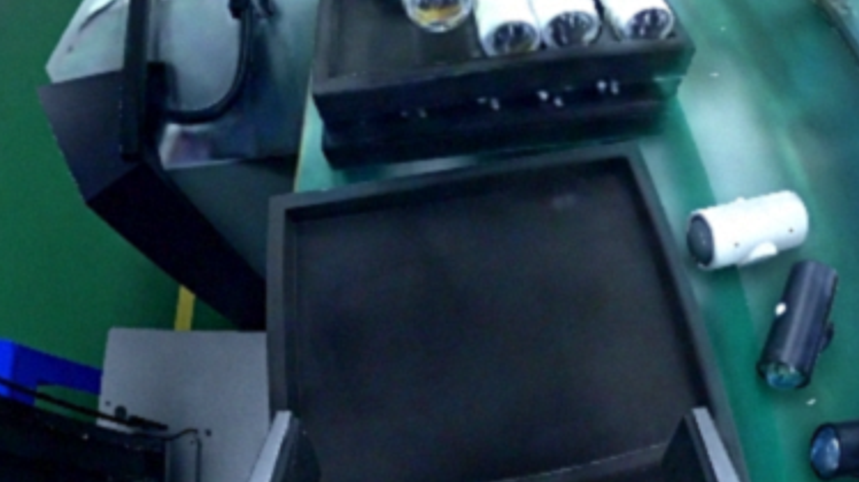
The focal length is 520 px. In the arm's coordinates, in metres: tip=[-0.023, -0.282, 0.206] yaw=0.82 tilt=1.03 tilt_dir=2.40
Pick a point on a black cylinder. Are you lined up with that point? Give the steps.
Black cylinder: pixel (844, 453)
Spot straight below the gripper: (489, 466)
Error right in the image ≈ 0.269 m
Error up in the image ≈ -0.028 m (measured in the arm's xy plane; from this camera angle, the point appears above the landing spot)
Image right, in the arm's axes = (cos(yaw), sin(yaw)) = (cos(0.82), sin(0.82)) = (0.682, 0.731)
Image up, in the arm's axes = (-sin(yaw), cos(yaw)) = (-0.731, 0.682)
Move = error right × image right + error up × image up = 0.269 × (0.682, 0.731) + (-0.028) × (-0.731, 0.682) = (0.204, 0.178) m
Target = tip + move = (-0.023, -0.282) + (0.204, 0.178) = (0.181, -0.104) m
Distance to move = √(0.204² + 0.178²) = 0.271 m
Lined up (within 0.02 m)? 0.271 ≥ 0.02, so no
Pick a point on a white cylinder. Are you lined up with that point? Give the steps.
White cylinder: pixel (559, 10)
Spot straight below the gripper: (489, 466)
Error right in the image ≈ 0.060 m
Error up in the image ≈ 0.328 m
Image right, in the arm's axes = (cos(yaw), sin(yaw)) = (cos(0.82), sin(0.82)) = (0.682, 0.731)
Image up, in the arm's axes = (-sin(yaw), cos(yaw)) = (-0.731, 0.682)
Move = error right × image right + error up × image up = 0.060 × (0.682, 0.731) + 0.328 × (-0.731, 0.682) = (-0.199, 0.268) m
Target = tip + move = (-0.023, -0.282) + (-0.199, 0.268) = (-0.222, -0.014) m
Distance to move = √((-0.199)² + 0.268²) = 0.334 m
Lined up (within 0.02 m)? 0.334 ≥ 0.02, so no
